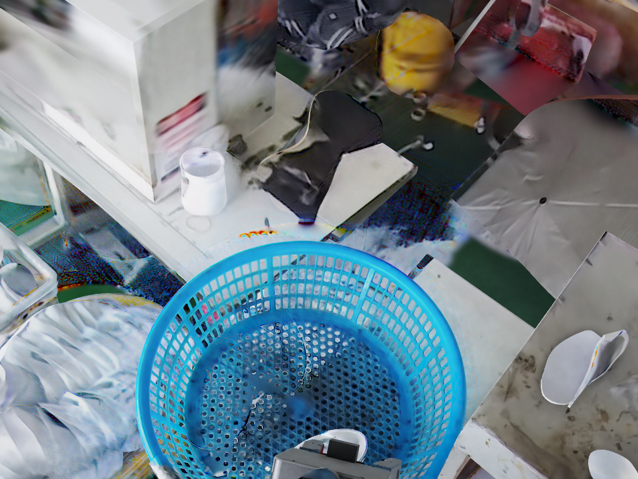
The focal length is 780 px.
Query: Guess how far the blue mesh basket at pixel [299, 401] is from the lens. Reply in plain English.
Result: The camera is separated from the blue mesh basket at pixel [299, 401] by 137 cm.
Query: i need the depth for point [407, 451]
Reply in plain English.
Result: The distance from the camera to point [407, 451] is 133 cm.
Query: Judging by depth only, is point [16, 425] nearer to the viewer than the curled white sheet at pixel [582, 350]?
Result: No
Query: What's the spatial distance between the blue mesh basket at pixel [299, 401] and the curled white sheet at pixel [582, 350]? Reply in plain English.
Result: The straight-line distance between the blue mesh basket at pixel [299, 401] and the curled white sheet at pixel [582, 350] is 53 cm.
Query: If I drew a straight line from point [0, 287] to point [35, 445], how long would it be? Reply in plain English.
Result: Measured point to point, point [0, 287] and point [35, 445] are 56 cm apart.
